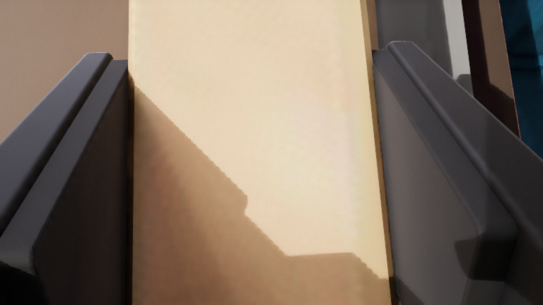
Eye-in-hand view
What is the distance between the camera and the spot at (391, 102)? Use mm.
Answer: about 60 mm
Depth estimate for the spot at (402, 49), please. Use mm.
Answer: about 69 mm
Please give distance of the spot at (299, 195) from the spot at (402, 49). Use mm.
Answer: about 26 mm
